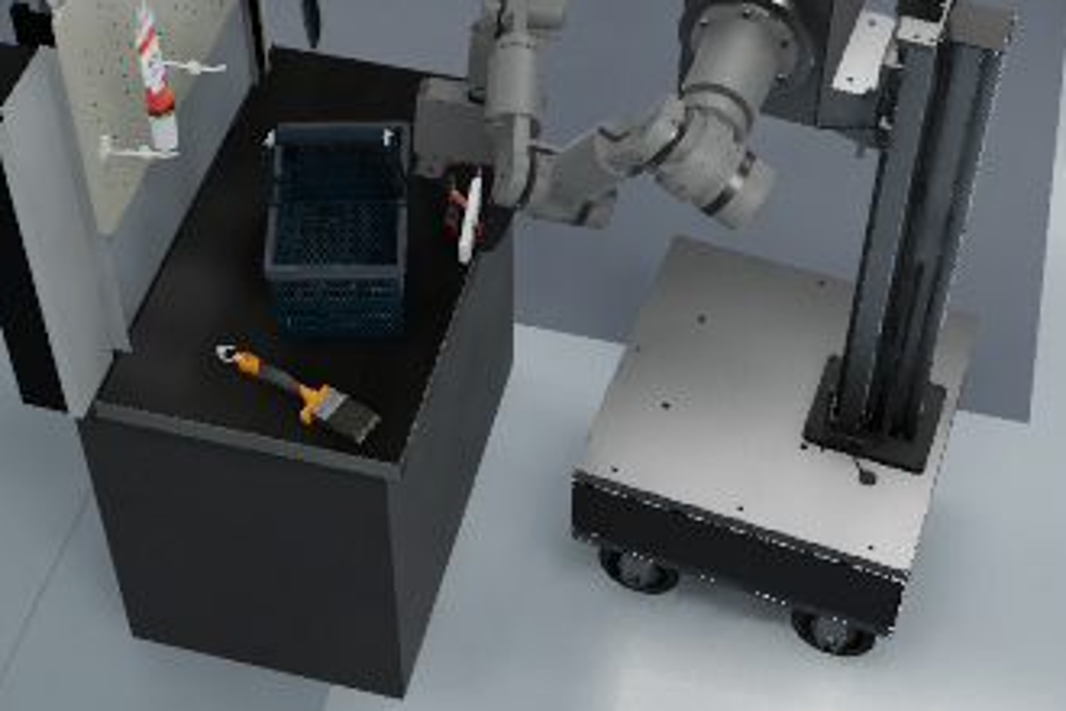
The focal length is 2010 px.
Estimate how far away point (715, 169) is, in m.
2.226
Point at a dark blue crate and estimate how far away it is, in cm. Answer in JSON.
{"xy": [279, 189], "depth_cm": 288.6}
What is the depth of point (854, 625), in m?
3.050
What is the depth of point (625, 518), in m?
3.076
